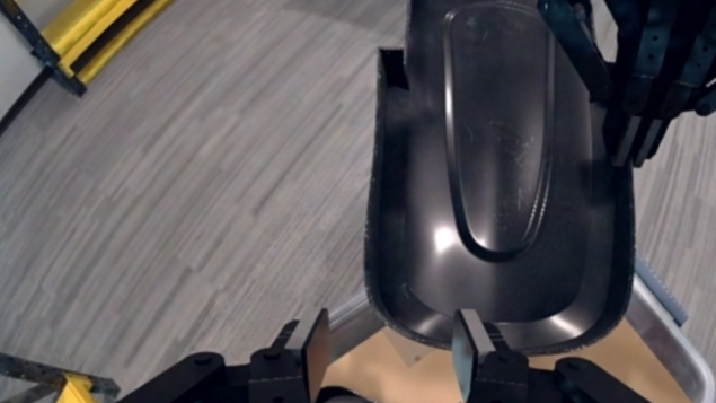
Aligning the TCP with the spot at (369,207) requires a shift to the left.
Compared with the jaws, the spot at (519,241) is off to the right.
From where the picture was taken, the spot at (519,241) is about 24.2 cm away.
The off-center distance of the spot at (430,388) from the gripper centerline is 3.8 cm to the right.
The approach depth from the fingertips to the spot at (430,388) is about 26.3 cm.
For the fingertips to be even with the spot at (369,207), the arm must advance 7.1 cm.
